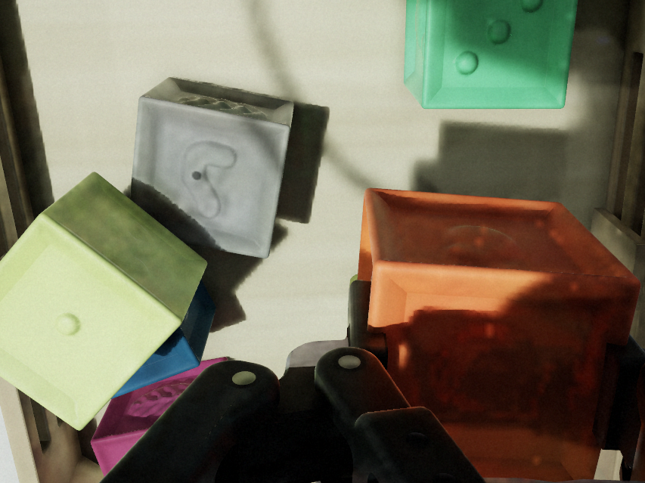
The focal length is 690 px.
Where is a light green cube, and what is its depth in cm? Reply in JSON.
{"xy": [54, 292], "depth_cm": 21.4}
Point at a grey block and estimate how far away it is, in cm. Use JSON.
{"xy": [187, 172], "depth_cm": 25.6}
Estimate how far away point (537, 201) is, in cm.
18.3
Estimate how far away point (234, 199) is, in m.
0.26
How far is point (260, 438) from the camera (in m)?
0.12
